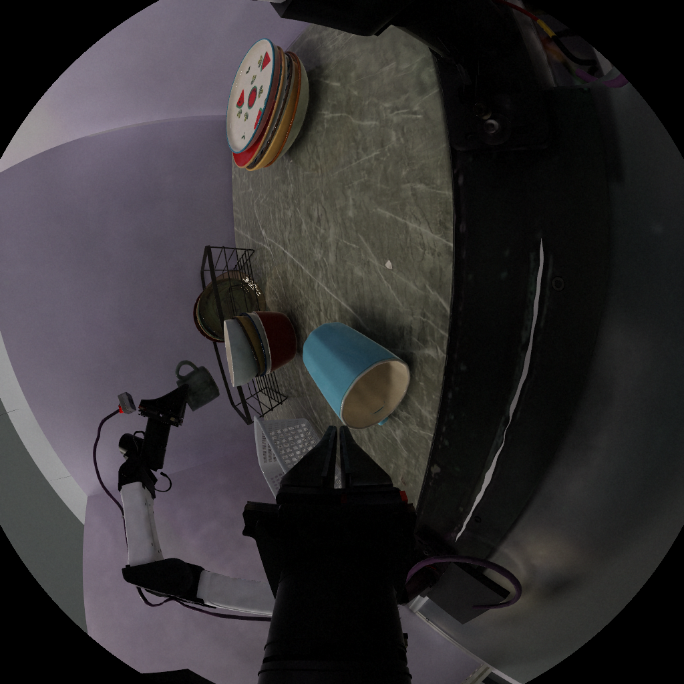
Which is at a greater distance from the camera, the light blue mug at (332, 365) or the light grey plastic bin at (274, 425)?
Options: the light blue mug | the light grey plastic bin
the light grey plastic bin
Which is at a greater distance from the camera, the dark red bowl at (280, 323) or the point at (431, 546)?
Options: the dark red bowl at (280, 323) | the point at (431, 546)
the dark red bowl at (280, 323)
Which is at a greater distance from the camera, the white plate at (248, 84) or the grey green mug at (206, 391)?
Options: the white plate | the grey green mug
the grey green mug
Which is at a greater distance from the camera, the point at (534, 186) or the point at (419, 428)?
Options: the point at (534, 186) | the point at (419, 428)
the point at (419, 428)
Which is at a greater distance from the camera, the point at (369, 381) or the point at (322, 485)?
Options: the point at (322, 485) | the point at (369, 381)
the point at (369, 381)
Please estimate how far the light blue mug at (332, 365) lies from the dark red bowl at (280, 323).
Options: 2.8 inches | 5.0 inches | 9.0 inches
9.0 inches
